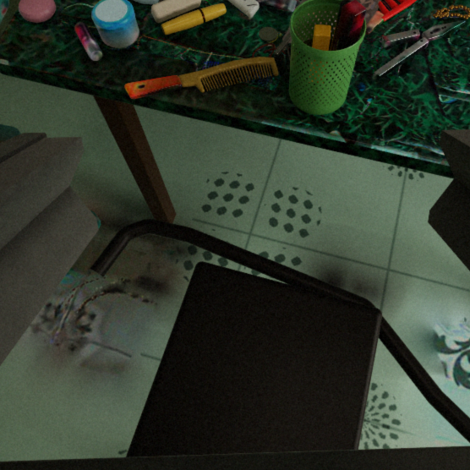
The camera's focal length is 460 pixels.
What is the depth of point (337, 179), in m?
1.398
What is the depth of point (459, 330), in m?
1.211
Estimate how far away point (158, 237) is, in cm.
131.7
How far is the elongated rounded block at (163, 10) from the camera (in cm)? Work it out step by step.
Real size ≈ 3.7 cm
Opposite edges: (152, 15), (178, 5)
Size in the image = sqrt((178 - 152)^2 + (15 - 5)^2) = 28 px
Depth = focal length * real size / size in the image = 460 * 3.7 / 28 = 60.8 cm
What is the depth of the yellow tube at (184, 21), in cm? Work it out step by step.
Real size ≈ 5.8 cm
Opposite edges: (162, 29), (202, 16)
Size in the image = sqrt((202 - 162)^2 + (29 - 16)^2) = 42 px
Depth = focal length * real size / size in the image = 460 * 5.8 / 42 = 63.5 cm
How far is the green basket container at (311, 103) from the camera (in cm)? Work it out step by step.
Real size ≈ 7.3 cm
Opposite edges: (290, 55), (356, 56)
Size in the image = sqrt((356 - 290)^2 + (56 - 55)^2) = 66 px
Depth = focal length * real size / size in the image = 460 * 7.3 / 66 = 50.9 cm
